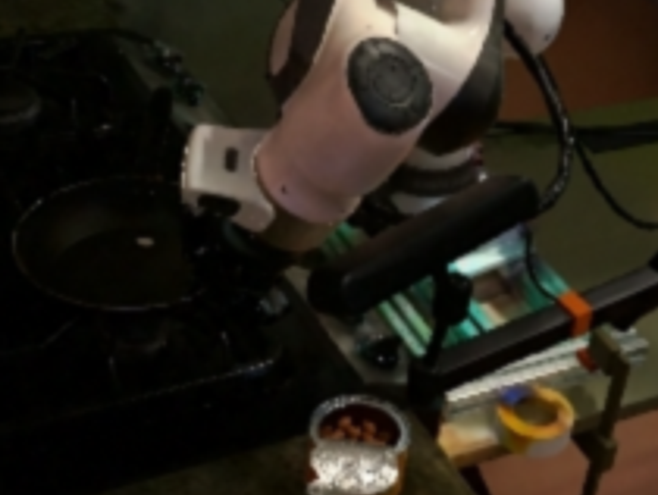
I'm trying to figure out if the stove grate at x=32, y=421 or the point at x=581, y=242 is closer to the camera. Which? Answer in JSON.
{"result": "stove grate at x=32, y=421"}
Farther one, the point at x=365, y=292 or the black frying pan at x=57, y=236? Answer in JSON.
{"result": "black frying pan at x=57, y=236"}
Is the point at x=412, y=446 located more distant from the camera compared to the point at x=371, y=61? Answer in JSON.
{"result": true}
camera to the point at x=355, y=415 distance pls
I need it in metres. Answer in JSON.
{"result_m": 1.166}
